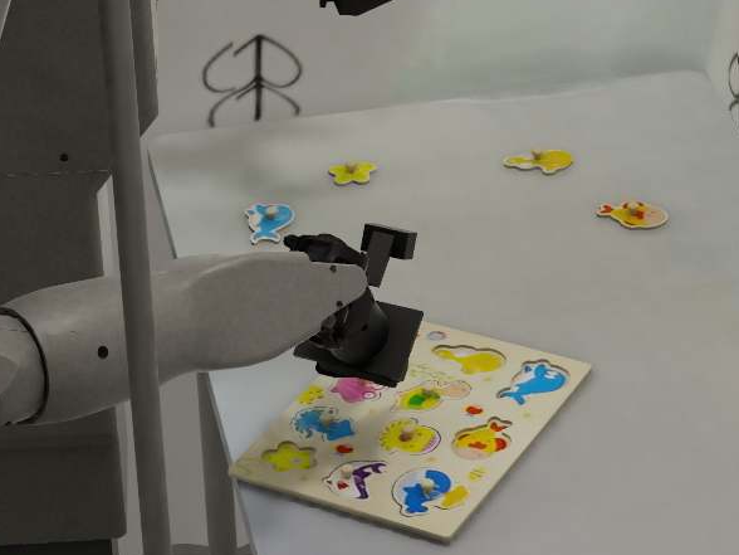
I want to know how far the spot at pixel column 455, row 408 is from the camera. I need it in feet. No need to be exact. Looks like 10 ft.
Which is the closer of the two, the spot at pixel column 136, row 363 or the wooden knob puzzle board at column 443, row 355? It looks like the spot at pixel column 136, row 363 is nearer.
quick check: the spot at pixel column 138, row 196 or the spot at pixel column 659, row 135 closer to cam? The spot at pixel column 138, row 196 is in front.
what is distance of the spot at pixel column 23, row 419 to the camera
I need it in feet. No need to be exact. It's 8 ft away.
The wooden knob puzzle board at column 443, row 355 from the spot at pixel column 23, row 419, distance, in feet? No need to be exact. The distance is about 2 ft.
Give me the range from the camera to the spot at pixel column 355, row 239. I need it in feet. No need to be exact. About 11 ft from the camera.
